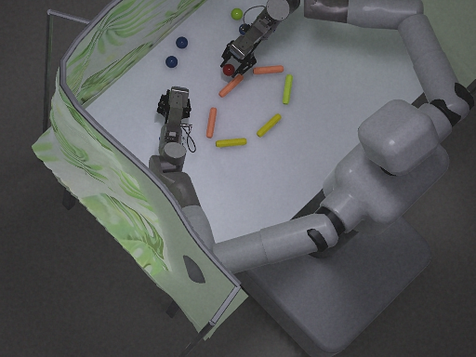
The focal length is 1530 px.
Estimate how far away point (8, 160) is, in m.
4.842
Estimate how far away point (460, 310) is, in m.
4.930
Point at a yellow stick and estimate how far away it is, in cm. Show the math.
Location: (244, 142)
Edges: (215, 144), (246, 141)
Span in the image = sqrt((246 - 215)^2 + (144 - 141)^2) = 31 px
Physical span ≈ 8.4 cm
Distance = focal length * physical span / span in the image = 1530 * 8.4 / 31 = 414.6 cm
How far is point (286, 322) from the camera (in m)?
4.673
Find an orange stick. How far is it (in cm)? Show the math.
Location: (214, 115)
Edges: (208, 138), (213, 108)
Span in the image = sqrt((213 - 208)^2 + (138 - 108)^2) = 30 px
Physical span ≈ 8.5 cm
Distance = focal length * physical span / span in the image = 1530 * 8.5 / 30 = 433.5 cm
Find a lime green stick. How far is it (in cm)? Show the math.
Location: (287, 89)
Edges: (285, 104), (289, 74)
Span in the image = sqrt((289 - 285)^2 + (104 - 74)^2) = 30 px
Physical span ≈ 8.7 cm
Distance = focal length * physical span / span in the image = 1530 * 8.7 / 30 = 443.7 cm
